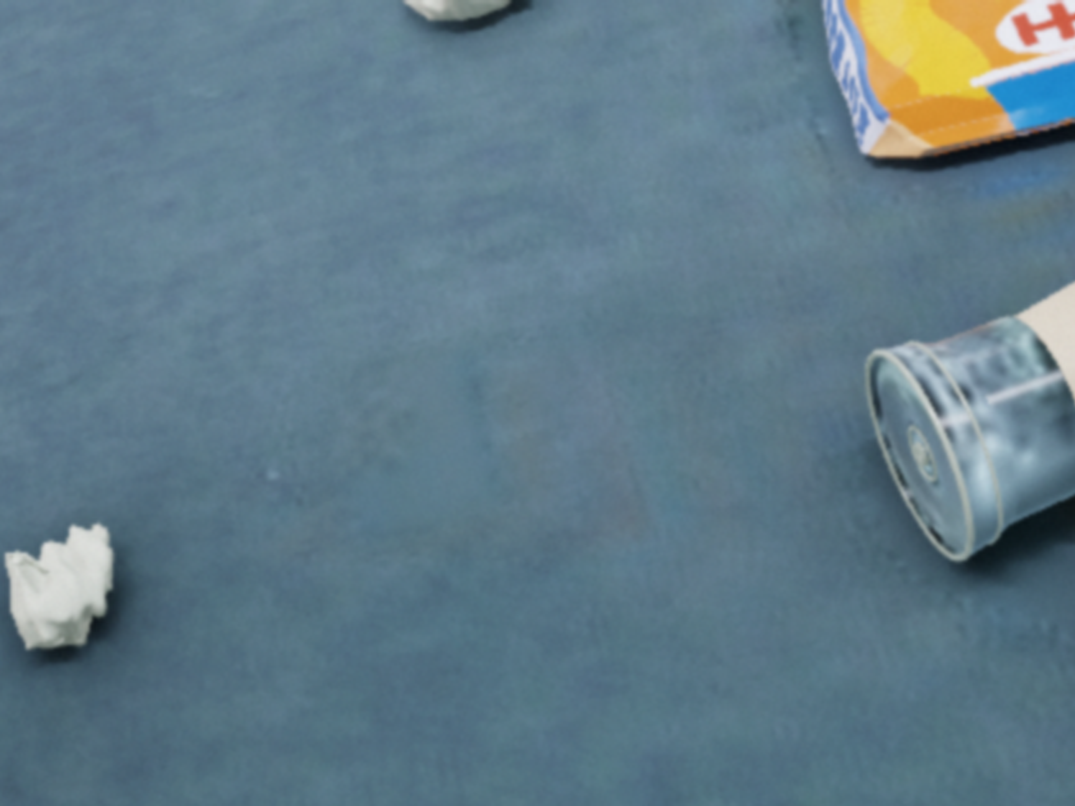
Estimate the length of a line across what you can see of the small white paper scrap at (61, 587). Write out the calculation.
True size ≈ 2.9 cm
Opposite edges: (57, 543), (68, 644)
Apparent size = √((68 − 57)² + (644 − 543)²) = 102 px
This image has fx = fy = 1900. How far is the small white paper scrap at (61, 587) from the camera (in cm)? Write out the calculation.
Depth = focal length × true size ÷ apparent size = 1900 × 2.9 ÷ 102 = 54.0 cm
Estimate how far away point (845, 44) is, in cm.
59.7
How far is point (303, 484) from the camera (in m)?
0.556
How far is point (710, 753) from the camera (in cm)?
48.1
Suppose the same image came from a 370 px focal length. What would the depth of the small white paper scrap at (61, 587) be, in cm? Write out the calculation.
Depth = focal length × true size ÷ apparent size = 370 × 2.9 ÷ 102 = 10.5 cm
